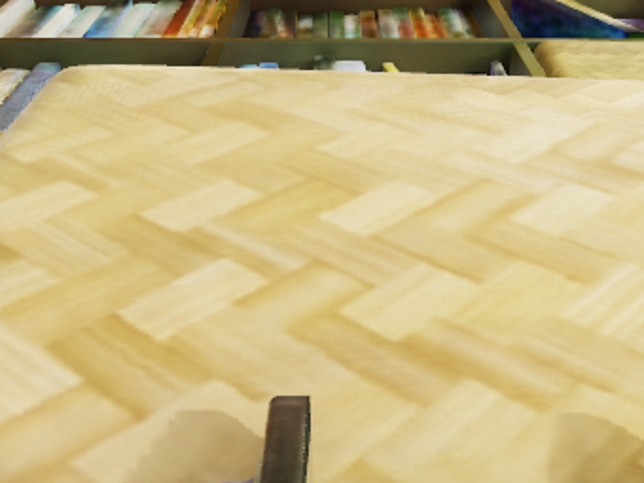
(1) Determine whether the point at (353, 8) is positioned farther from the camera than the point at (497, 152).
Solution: Yes.
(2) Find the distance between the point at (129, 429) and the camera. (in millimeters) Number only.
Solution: 175
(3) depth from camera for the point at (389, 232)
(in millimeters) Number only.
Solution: 253
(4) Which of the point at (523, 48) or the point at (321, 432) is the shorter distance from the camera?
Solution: point at (321, 432)
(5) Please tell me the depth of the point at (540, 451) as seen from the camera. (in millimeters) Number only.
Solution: 169
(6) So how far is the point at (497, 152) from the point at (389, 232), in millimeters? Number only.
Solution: 76
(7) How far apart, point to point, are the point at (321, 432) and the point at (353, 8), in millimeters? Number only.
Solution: 1322
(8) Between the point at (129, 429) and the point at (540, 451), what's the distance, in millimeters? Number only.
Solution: 78
